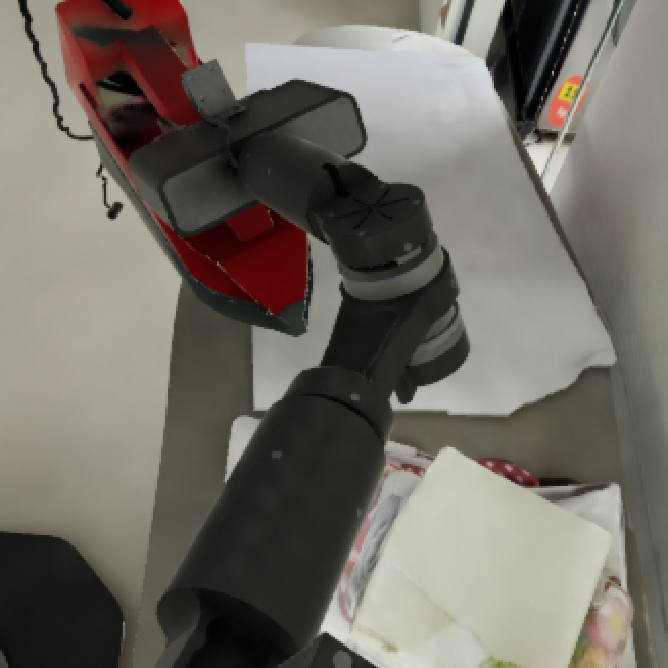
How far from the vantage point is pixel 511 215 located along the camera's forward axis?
0.99 m

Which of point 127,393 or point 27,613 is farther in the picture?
point 127,393

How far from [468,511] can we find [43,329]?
134.0 cm

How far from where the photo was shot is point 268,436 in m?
0.40

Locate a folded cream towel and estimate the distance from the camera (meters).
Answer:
[507,619], 0.627 meters

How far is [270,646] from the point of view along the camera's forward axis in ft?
1.15

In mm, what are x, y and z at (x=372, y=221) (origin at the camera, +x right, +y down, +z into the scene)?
(20, -58, 483)

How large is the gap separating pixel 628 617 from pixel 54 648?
3.545ft

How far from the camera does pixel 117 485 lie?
168.1 cm

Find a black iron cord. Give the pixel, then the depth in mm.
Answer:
(107, 1), 729 mm

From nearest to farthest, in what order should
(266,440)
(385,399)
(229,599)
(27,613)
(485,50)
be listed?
(229,599) → (266,440) → (385,399) → (27,613) → (485,50)

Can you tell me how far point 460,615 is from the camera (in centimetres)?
62.5

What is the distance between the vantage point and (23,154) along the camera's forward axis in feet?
6.78

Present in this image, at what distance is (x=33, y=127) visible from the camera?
211.3cm

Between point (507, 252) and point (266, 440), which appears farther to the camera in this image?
point (507, 252)

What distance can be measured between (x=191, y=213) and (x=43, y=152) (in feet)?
5.27

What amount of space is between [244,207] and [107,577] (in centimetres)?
113.0

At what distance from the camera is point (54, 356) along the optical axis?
5.918 ft

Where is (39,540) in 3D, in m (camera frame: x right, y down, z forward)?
(-0.476, 0.332, 1.580)
